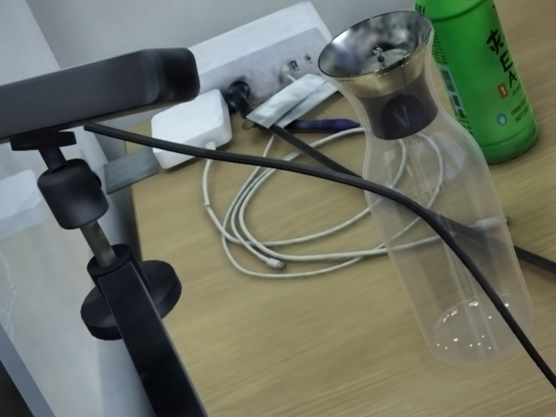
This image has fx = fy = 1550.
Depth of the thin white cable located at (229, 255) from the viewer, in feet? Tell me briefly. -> 4.6 feet from the camera.
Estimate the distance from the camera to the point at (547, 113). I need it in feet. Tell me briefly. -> Somewhere near 4.6 feet.
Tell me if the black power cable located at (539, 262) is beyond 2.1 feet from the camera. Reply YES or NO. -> YES.
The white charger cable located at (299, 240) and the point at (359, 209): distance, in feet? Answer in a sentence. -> My estimate is 0.2 feet.
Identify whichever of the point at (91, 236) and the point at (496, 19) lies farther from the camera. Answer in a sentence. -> The point at (496, 19) sits farther back.
